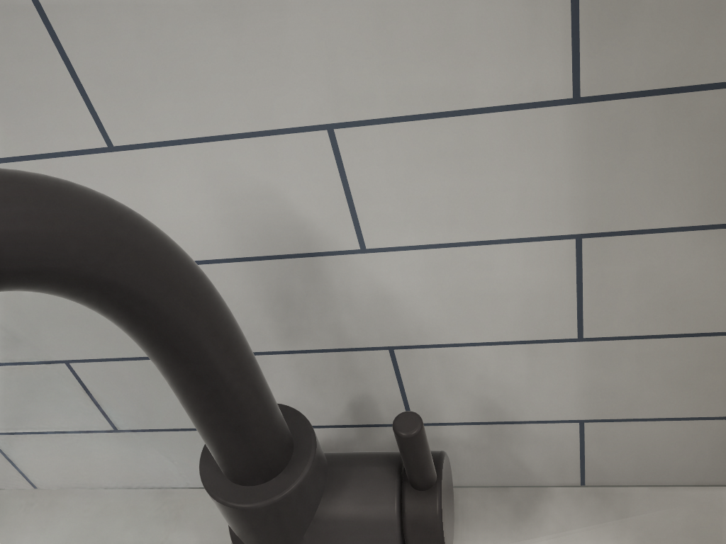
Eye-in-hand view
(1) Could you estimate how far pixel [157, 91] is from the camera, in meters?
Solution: approx. 0.165 meters
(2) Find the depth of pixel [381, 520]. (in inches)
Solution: approx. 8.3 inches
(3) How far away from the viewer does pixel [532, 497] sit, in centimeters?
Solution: approx. 25.8 centimeters
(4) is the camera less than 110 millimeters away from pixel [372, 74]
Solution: no
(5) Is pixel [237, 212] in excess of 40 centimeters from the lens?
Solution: no
